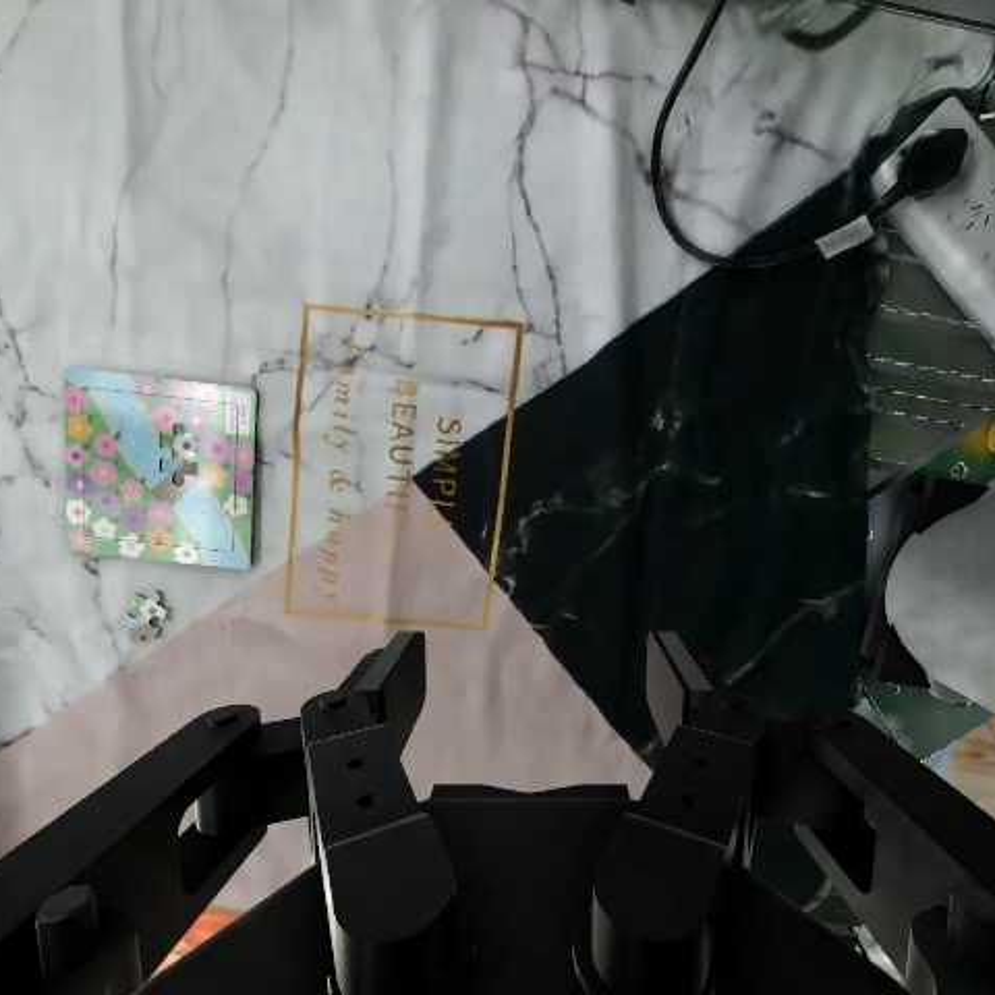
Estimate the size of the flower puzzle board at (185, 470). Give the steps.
Physical size ≈ 15.0 cm
Opposite edges: (66, 458), (256, 478)
Size in the image = sqrt((256 - 66)^2 + (478 - 458)^2) = 191 px
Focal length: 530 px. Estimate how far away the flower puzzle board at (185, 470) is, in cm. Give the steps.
Distance = focal length * physical size / size in the image = 530 * 15.0 / 191 = 41.6 cm
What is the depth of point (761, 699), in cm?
46.4
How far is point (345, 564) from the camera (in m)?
0.444
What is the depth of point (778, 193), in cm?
40.8
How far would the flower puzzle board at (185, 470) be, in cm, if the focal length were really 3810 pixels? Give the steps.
Distance = focal length * physical size / size in the image = 3810 * 15.0 / 191 = 299.2 cm
